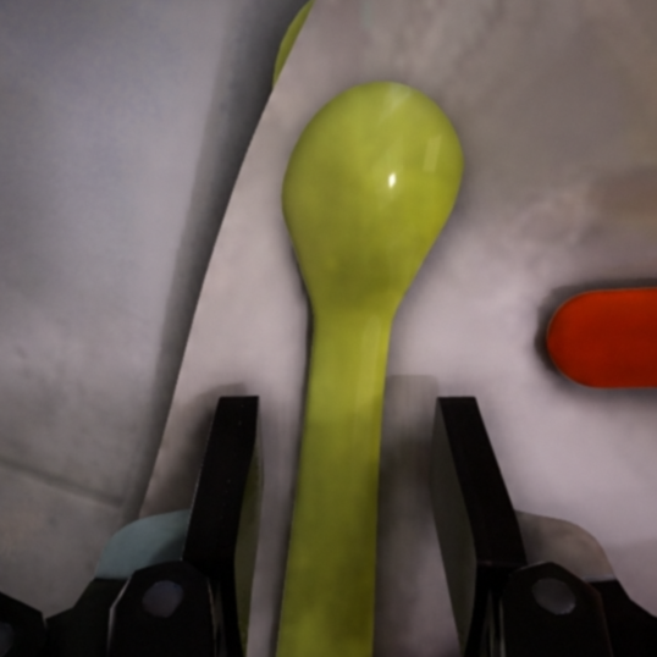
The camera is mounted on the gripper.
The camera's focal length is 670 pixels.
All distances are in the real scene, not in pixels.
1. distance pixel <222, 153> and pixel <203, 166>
0.004 m
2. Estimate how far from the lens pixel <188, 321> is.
0.128 m
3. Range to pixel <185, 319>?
0.128 m
